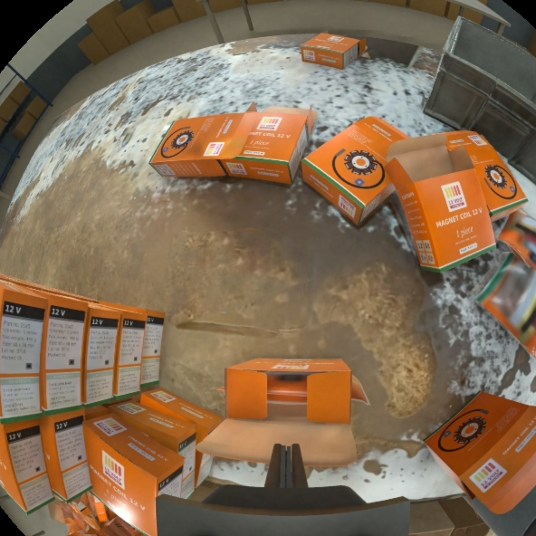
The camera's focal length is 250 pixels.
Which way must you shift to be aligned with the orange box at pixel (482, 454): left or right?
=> right
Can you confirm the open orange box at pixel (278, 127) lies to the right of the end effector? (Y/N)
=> N
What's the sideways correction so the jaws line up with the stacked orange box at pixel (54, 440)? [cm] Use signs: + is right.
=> -20.8
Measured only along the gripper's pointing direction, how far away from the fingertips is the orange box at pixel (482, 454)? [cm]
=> 4.6
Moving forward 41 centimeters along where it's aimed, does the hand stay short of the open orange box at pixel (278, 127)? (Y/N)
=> N
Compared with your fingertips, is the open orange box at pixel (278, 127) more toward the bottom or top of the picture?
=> top
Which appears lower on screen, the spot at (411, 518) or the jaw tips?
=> the spot at (411, 518)
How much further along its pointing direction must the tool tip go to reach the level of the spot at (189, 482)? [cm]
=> 12.3
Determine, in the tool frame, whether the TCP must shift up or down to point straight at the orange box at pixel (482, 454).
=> down
